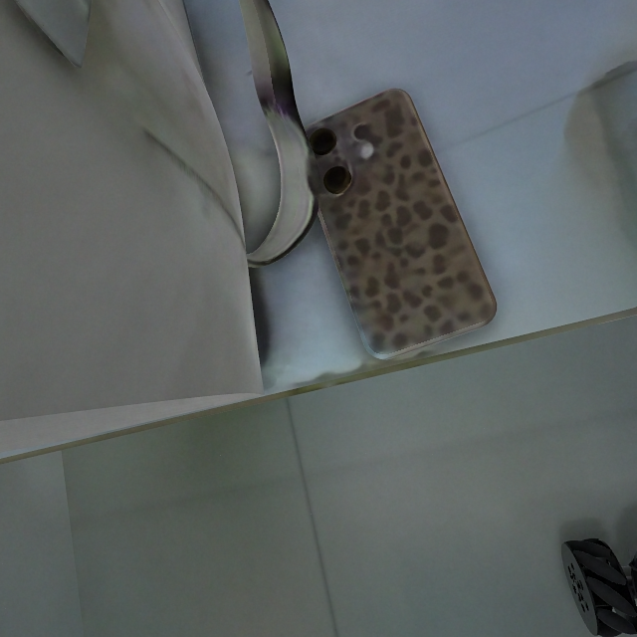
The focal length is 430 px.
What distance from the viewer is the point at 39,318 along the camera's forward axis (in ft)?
0.270

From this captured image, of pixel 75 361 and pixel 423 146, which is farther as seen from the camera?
pixel 423 146

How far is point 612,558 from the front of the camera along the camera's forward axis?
29.85 inches

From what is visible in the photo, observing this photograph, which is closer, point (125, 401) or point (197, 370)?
point (125, 401)

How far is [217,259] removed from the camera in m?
0.159

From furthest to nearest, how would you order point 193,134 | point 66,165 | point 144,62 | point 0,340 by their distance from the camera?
point 193,134
point 144,62
point 66,165
point 0,340

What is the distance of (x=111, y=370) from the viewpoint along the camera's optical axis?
0.098 metres

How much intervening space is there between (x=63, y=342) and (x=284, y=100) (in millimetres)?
199

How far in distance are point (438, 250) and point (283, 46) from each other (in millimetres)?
127

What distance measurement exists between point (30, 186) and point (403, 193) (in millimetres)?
199

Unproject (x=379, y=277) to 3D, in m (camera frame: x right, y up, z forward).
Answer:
(0.035, 0.023, 0.245)

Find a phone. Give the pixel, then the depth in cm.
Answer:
(375, 220), 25.0 cm

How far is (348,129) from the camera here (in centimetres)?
26.0

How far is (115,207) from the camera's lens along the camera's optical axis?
0.354 feet

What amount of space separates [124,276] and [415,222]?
177 millimetres

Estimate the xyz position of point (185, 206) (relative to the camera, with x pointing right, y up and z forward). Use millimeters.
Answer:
(-43, 36, 140)

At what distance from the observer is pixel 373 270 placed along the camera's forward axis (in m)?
0.246

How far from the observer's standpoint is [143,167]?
121 mm
